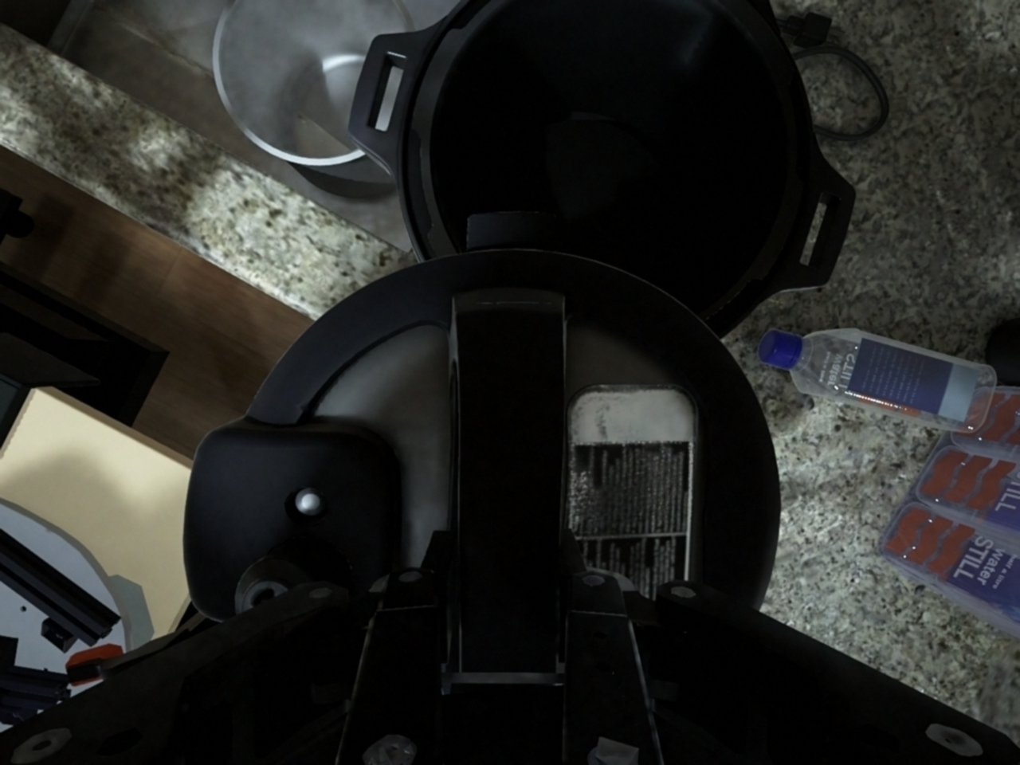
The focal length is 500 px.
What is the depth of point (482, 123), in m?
0.35
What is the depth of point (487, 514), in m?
0.14
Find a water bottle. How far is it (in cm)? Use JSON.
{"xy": [838, 363], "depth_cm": 41.4}
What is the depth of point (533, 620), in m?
0.14
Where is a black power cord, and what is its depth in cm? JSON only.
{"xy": [814, 36], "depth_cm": 44.1}
